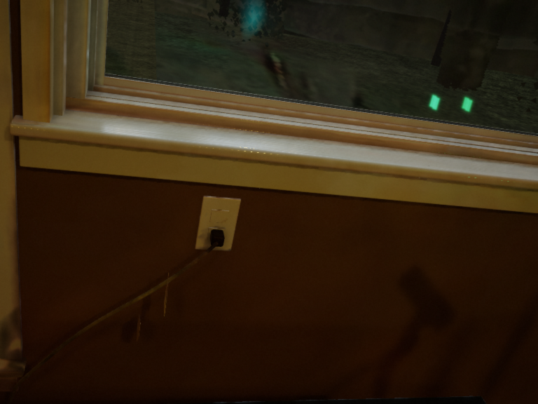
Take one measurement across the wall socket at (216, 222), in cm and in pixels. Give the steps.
Physical span ≈ 7.1 cm
Opposite edges: (199, 220), (235, 226)
Span in pixels = √((235 - 199)² + (226 - 220)²) = 36 px
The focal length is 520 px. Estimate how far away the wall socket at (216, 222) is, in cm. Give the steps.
Distance from the camera = focal length · physical span / span in pixels = 520 · 7.1 / 36 = 102.6 cm
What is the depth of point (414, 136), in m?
1.063
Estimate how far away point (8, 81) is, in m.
0.778
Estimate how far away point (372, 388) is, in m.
1.333
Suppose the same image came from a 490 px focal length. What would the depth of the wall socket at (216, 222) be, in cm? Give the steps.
Distance from the camera = focal length · physical span / span in pixels = 490 · 7.1 / 36 = 96.6 cm
